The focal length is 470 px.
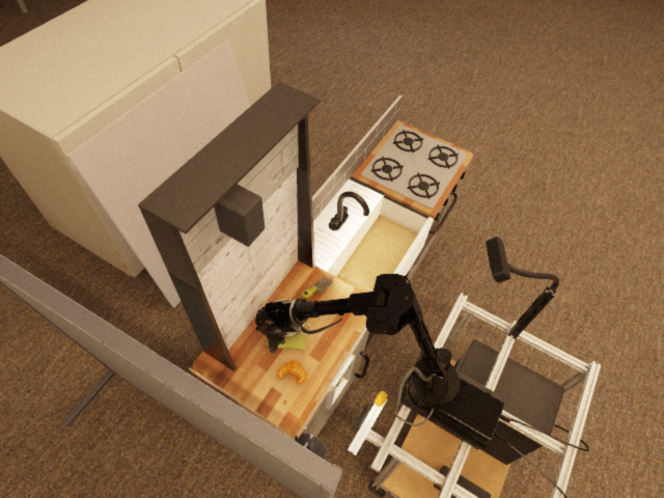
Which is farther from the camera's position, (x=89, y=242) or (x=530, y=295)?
(x=530, y=295)

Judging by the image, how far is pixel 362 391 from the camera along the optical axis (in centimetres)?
158.8

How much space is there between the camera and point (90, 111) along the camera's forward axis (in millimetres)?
1259

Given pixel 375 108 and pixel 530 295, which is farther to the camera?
pixel 375 108

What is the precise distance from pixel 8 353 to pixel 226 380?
1.027 m

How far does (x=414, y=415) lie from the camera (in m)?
1.551

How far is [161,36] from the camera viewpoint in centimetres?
146.5

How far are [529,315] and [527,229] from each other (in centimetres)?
107.0

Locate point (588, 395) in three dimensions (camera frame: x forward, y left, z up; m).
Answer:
(1.081, -0.594, -0.339)

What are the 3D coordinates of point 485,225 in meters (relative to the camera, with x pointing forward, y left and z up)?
(2.029, -0.664, 0.101)

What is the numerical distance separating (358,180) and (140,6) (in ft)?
3.094

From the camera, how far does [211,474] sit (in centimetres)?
141.9

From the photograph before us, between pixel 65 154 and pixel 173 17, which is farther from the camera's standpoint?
pixel 173 17

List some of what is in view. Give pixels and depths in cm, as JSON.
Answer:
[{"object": "orange croissant", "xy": [292, 365], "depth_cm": 105.5}]

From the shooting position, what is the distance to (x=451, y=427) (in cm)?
97.8

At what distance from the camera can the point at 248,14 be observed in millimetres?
1607

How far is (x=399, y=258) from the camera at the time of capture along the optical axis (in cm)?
138.2

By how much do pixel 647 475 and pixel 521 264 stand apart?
0.822 metres
